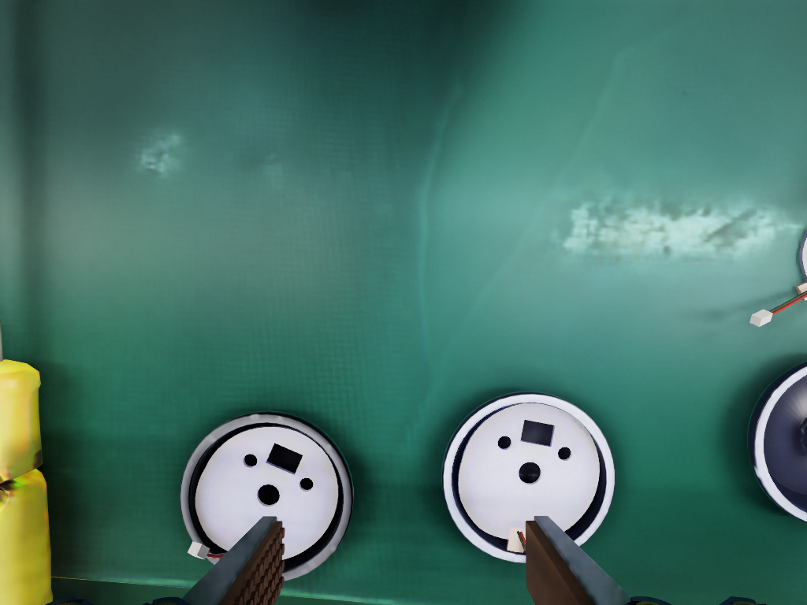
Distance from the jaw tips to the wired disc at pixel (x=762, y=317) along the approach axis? roughly 0.014 meters
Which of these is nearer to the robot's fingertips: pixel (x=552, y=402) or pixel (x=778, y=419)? pixel (x=552, y=402)
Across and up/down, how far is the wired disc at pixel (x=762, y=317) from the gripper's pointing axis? right: 0.131 meters; up: 0.073 meters
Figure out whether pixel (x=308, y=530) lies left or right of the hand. left
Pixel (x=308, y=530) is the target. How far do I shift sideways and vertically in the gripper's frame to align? left: 0.038 meters; down: 0.010 meters
